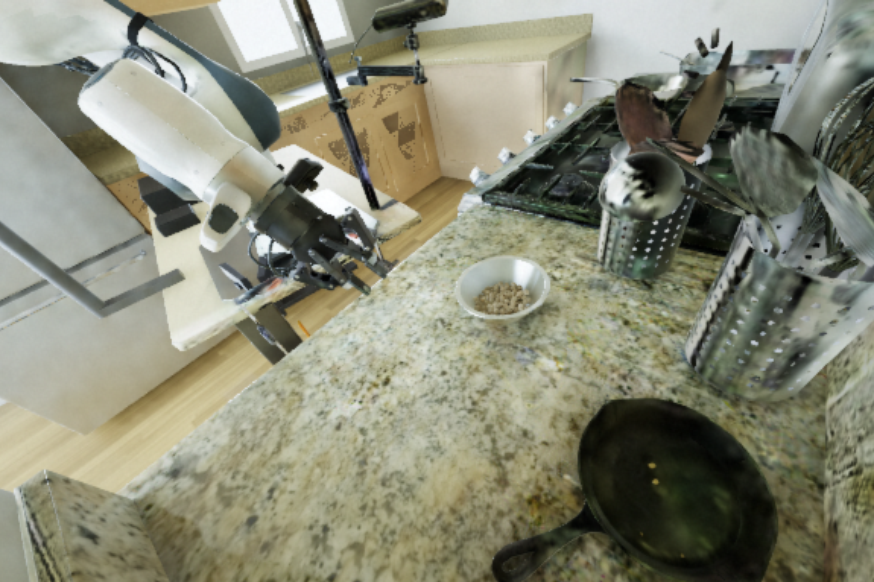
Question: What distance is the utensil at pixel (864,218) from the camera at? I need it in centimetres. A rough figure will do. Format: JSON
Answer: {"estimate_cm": 16}

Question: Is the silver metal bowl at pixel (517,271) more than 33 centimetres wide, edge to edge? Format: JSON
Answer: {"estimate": false}

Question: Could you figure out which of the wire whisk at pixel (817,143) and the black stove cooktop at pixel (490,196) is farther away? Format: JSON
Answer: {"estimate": "black stove cooktop"}

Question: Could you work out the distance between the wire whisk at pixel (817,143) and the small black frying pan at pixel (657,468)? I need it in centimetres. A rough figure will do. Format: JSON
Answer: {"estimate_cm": 33}

